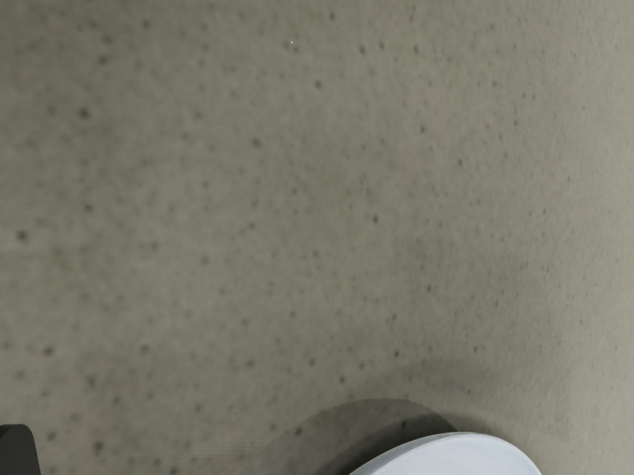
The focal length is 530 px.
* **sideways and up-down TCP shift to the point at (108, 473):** 72 mm to the left, 71 mm down.
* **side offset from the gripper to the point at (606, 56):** 175 mm to the right.
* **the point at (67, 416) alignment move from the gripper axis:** 81 mm to the left, 48 mm down.
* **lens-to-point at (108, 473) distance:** 166 mm.
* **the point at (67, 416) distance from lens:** 157 mm.
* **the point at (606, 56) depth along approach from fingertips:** 292 mm.
